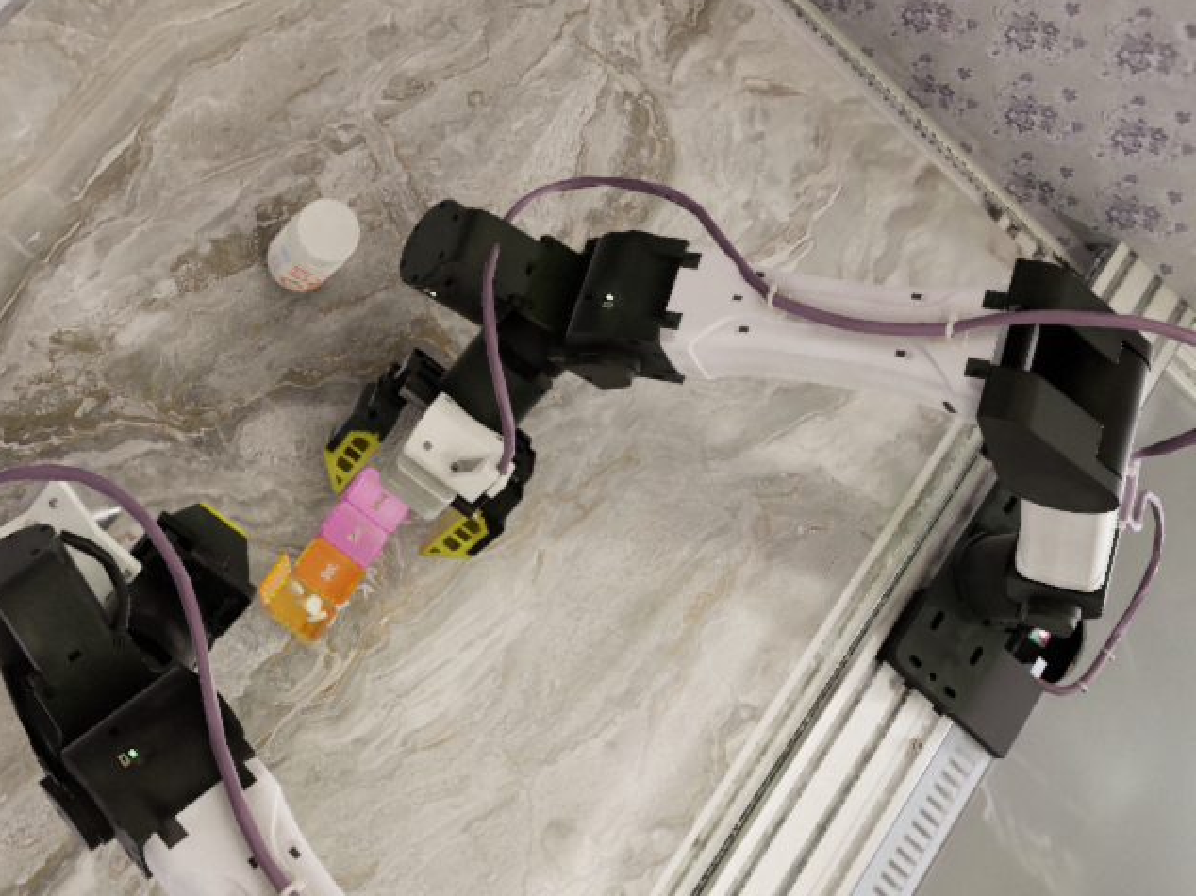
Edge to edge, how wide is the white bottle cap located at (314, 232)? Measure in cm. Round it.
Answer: 4cm
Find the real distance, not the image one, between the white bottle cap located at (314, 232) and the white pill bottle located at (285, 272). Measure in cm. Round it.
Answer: 5cm
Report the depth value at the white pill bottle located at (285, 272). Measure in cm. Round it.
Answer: 110cm
